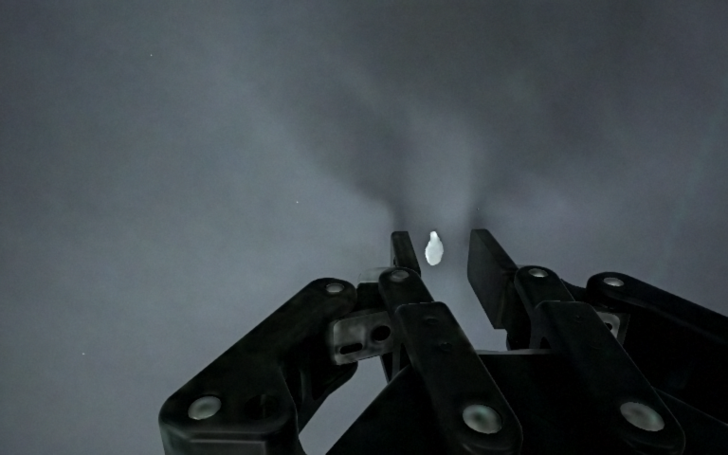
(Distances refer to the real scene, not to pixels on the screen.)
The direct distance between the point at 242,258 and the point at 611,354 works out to 138 mm.
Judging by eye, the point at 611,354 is 81 mm from the camera.
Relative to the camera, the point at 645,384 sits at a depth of 73 mm.
